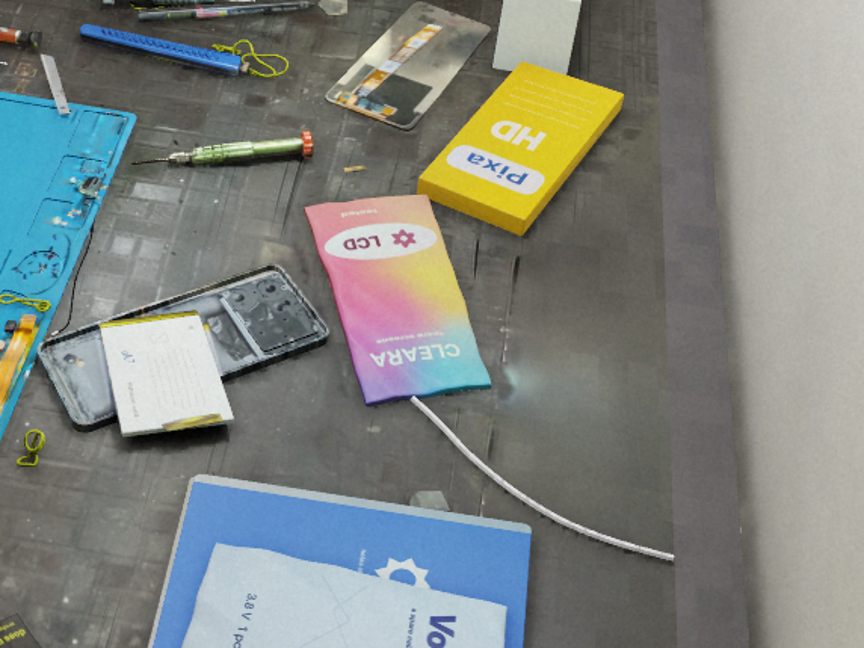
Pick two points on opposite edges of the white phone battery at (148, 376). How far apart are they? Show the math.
Physical span ≈ 6.5 cm
Edge pixels: (111, 384), (214, 362)
Span in the image = √((214 − 111)² + (384 − 362)²) = 105 px
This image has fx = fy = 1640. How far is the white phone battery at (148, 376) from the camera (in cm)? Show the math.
Depth = focal length × physical span ÷ span in the image = 1640 × 6.5 ÷ 105 = 101.5 cm
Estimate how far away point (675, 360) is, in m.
1.065
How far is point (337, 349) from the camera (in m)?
1.048
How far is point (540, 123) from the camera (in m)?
1.229
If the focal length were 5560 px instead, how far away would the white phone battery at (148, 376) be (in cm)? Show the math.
Depth = focal length × physical span ÷ span in the image = 5560 × 6.5 ÷ 105 = 344.2 cm
